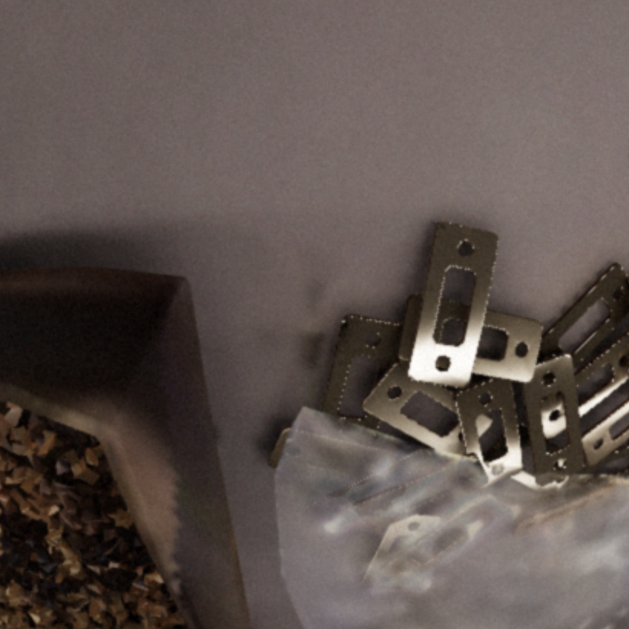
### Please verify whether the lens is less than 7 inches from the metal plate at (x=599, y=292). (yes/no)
Yes.

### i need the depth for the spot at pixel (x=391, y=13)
Roughly 93 millimeters.

